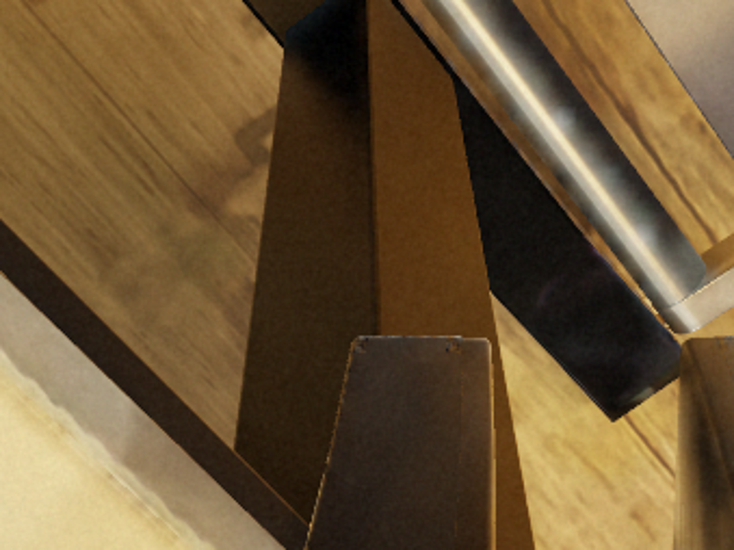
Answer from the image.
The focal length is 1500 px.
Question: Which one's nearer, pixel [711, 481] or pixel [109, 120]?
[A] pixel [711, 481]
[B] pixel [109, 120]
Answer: [A] pixel [711, 481]

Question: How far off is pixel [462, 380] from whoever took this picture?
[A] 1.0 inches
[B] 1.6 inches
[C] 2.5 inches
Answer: [C] 2.5 inches

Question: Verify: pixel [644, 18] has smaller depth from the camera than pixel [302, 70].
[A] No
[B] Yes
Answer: [B] Yes

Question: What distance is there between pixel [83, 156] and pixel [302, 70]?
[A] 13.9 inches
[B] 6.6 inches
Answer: [A] 13.9 inches

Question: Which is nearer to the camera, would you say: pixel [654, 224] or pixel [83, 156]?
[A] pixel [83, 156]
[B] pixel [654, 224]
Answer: [B] pixel [654, 224]

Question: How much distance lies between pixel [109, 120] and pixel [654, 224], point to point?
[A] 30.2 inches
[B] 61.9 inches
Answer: [A] 30.2 inches

